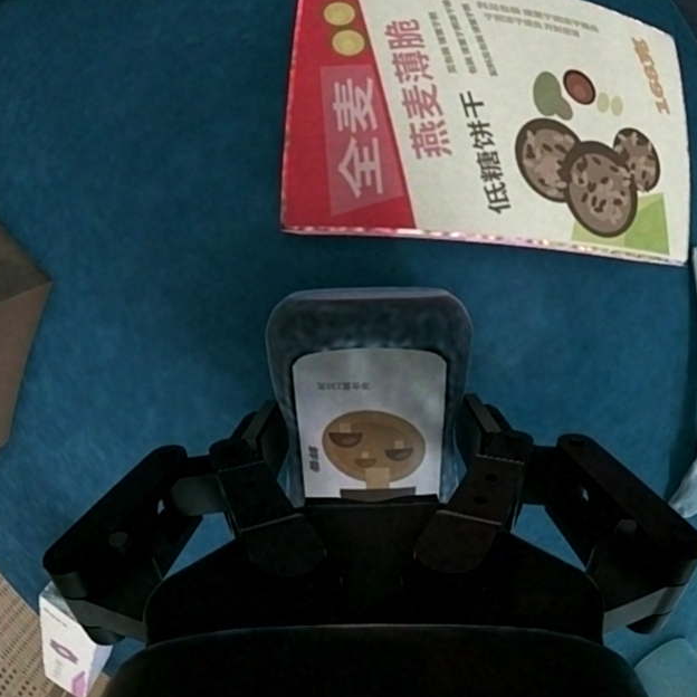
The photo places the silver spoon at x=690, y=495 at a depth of 17.0 cm.
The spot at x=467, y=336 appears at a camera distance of 12.1 cm.
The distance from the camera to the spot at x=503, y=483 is 7.7 cm.
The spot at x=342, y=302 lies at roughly 11.7 cm from the camera.
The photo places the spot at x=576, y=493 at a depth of 9.6 cm.
